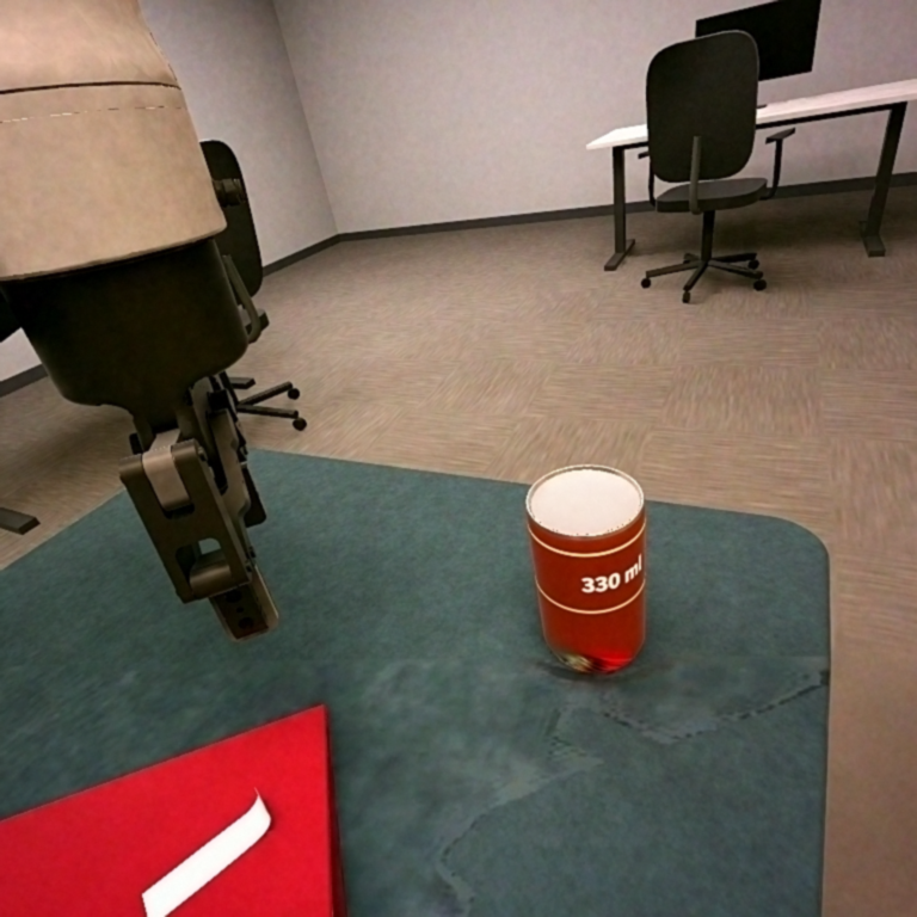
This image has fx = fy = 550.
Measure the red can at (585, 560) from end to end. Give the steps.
Real span: about 12.7 cm
Edge pixels: (585, 464), (585, 670)
Span in the image = 670 - 464 = 206 px
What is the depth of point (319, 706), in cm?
34.9
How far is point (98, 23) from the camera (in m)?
0.159
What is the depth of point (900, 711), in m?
0.995
